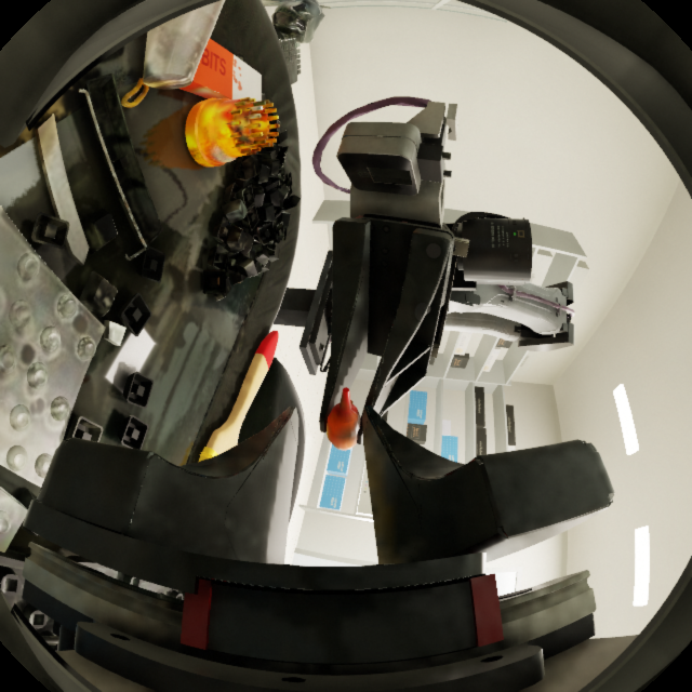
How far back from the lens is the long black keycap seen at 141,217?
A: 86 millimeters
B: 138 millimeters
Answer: B: 138 millimeters
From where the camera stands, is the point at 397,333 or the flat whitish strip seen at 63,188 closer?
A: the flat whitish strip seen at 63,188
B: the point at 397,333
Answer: A: the flat whitish strip seen at 63,188
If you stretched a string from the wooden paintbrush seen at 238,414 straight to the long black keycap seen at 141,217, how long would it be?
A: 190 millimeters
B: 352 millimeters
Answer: A: 190 millimeters
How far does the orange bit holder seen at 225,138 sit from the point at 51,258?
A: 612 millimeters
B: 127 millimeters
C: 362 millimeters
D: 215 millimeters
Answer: B: 127 millimeters
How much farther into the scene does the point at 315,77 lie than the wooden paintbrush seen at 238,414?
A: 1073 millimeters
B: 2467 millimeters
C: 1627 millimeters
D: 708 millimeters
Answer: A: 1073 millimeters
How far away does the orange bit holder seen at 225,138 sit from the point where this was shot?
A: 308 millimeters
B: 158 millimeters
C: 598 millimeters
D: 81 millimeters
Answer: B: 158 millimeters
